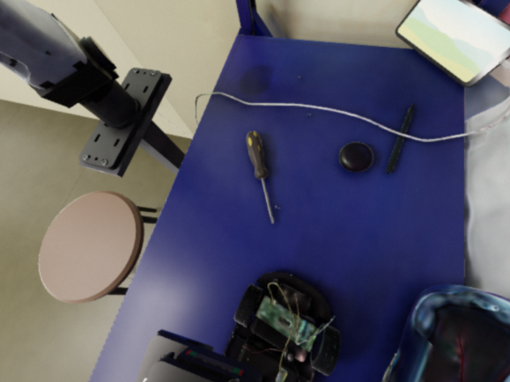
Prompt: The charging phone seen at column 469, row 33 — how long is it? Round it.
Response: My estimate is 16 centimeters.

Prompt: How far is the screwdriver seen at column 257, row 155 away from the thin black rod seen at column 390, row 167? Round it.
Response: Looks like 19 centimeters.

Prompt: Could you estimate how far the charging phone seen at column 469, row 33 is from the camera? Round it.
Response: It's 31 centimeters away.

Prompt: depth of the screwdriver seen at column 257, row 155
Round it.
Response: 32 centimeters.

